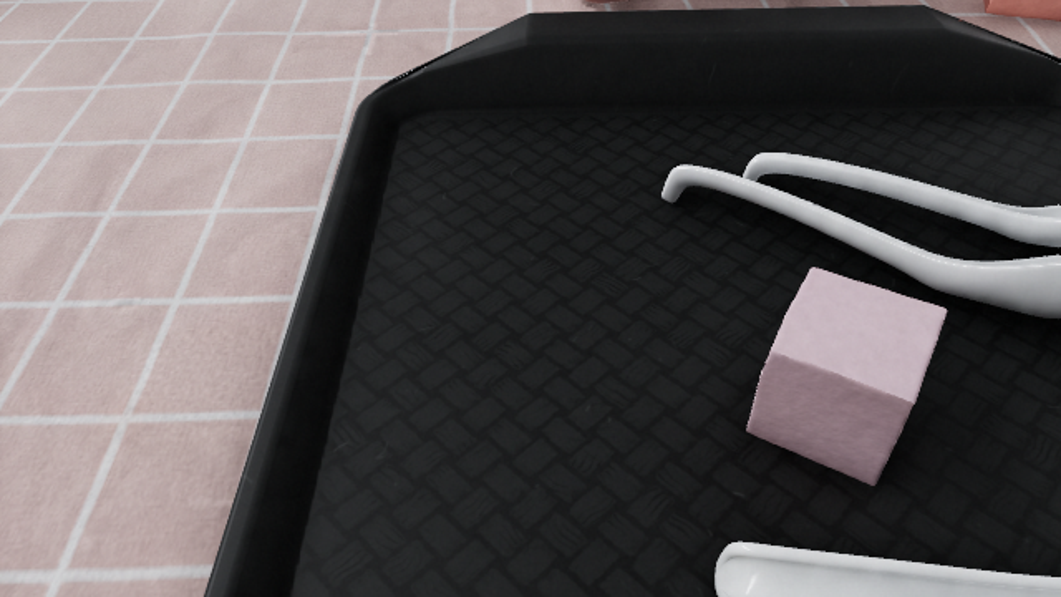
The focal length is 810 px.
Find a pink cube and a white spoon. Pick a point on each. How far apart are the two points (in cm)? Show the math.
Pink cube: pixel (856, 377), depth ≈ 18.6 cm
White spoon: pixel (1030, 277), depth ≈ 22.4 cm
Difference in the image plane ≈ 6.7 cm
Depth difference = 22.4 − 18.6 = 3.8 cm
Straight-line distance = √(difference in the image plane² + depth difference²) = √(6.7² + 3.8²) = 7.7 cm
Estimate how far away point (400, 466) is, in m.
0.211
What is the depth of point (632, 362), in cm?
23.5
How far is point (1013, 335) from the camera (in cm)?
23.9
